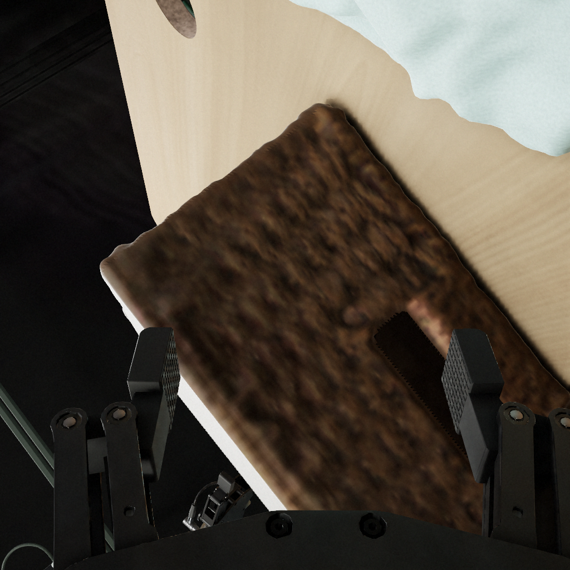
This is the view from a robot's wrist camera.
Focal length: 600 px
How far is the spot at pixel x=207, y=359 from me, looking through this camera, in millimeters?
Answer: 230 mm.
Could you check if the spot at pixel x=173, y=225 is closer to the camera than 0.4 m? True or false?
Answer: True.
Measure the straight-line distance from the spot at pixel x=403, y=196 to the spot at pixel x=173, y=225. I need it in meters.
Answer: roughly 0.099 m
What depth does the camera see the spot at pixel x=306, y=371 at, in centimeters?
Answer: Maybe 23.8 cm.
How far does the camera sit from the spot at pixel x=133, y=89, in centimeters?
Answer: 52.2 cm, roughly.
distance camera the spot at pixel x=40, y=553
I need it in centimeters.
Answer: Roughly 150.2 cm.
